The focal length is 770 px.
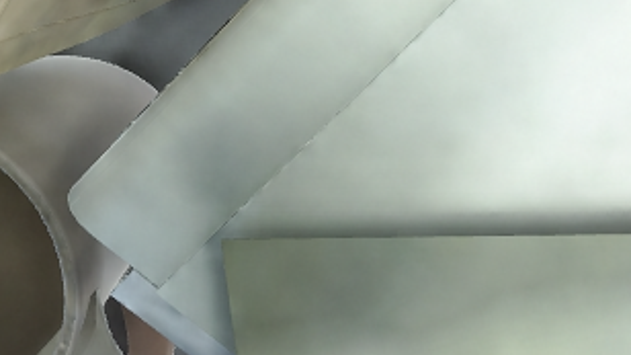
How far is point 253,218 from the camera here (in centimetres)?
12.9

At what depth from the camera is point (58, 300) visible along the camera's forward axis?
0.241 meters

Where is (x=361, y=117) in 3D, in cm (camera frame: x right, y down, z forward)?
(0.8, -0.9, 12.1)

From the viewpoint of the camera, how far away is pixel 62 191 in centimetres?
18.3

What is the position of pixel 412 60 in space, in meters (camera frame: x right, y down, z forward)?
(0.015, -0.018, 0.117)

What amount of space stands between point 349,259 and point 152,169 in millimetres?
36

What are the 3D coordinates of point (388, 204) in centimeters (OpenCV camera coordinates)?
(1.2, 0.4, 12.6)

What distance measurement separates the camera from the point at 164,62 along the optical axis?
0.880 ft

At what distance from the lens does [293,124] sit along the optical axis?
4.93 inches

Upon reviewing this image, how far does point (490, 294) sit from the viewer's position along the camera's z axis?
11.8 cm

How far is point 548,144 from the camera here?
0.391 feet

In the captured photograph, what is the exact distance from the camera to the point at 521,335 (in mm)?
120

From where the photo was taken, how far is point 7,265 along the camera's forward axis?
25.8 cm
